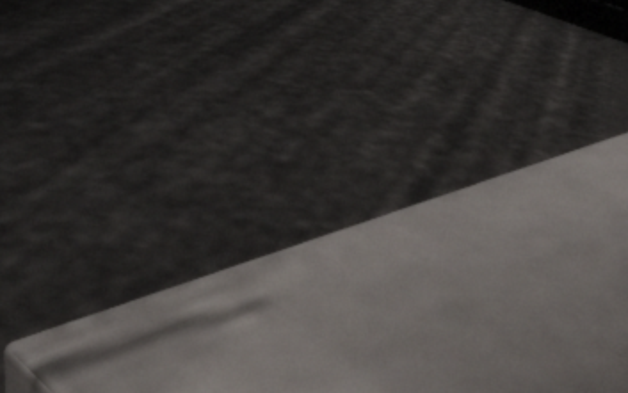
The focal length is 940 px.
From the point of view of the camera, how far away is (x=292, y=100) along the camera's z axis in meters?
0.673

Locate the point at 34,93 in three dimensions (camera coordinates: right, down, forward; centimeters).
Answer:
(-18.0, -6.7, 62.6)

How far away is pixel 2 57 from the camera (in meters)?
0.678

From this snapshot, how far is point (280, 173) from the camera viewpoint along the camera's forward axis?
0.561 metres

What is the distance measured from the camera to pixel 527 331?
1.097 feet

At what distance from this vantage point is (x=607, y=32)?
95.1cm

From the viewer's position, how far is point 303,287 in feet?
1.130

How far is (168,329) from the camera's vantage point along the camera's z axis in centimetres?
31.2

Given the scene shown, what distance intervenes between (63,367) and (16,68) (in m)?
0.419

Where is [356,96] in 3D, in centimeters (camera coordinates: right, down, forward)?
(3.2, -7.3, 69.6)

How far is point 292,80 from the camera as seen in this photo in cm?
71.0

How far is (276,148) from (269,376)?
1.019ft

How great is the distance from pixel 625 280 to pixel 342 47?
467mm

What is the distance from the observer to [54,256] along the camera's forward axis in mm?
449

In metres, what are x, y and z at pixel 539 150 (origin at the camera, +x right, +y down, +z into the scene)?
(0.157, -0.032, 0.645)
